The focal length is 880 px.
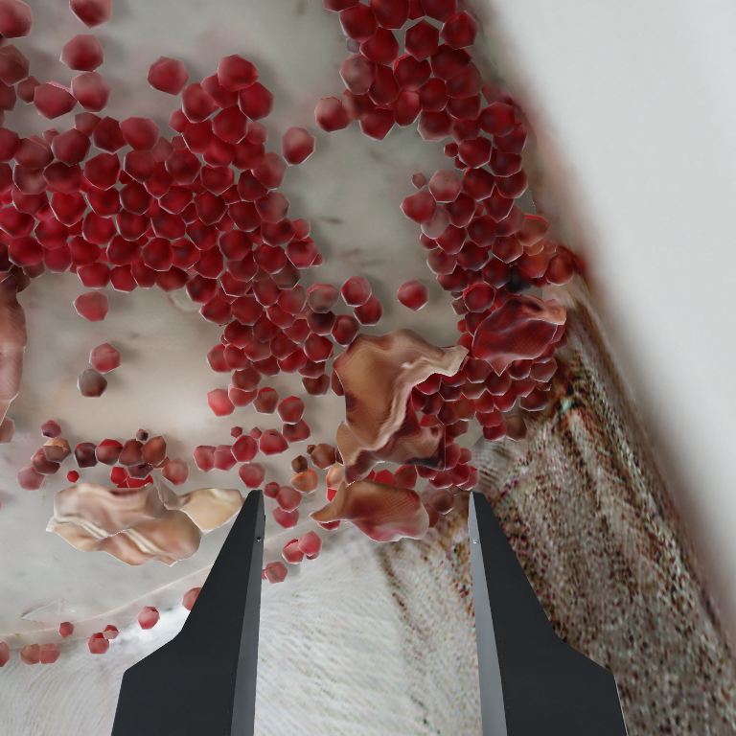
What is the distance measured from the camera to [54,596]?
0.183 metres

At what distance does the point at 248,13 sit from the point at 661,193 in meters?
0.066

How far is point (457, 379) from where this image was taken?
0.478ft

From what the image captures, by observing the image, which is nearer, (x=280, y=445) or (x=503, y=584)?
(x=503, y=584)

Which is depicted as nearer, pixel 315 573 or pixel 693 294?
pixel 693 294

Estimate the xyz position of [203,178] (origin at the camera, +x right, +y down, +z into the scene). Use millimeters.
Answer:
(-22, -26, 119)

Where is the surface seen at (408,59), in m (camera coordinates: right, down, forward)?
(0.005, -0.039, 0.110)

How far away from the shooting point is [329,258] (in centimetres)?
13.2

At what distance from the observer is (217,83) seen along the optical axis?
110 mm

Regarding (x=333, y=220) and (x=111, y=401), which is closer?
(x=333, y=220)

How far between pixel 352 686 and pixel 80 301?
0.281 feet

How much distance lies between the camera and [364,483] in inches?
6.23

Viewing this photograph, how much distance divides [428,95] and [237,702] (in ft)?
0.252

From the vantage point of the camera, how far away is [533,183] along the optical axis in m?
0.128

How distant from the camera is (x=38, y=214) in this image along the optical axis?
0.121 m

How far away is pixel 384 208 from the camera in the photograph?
12.7cm
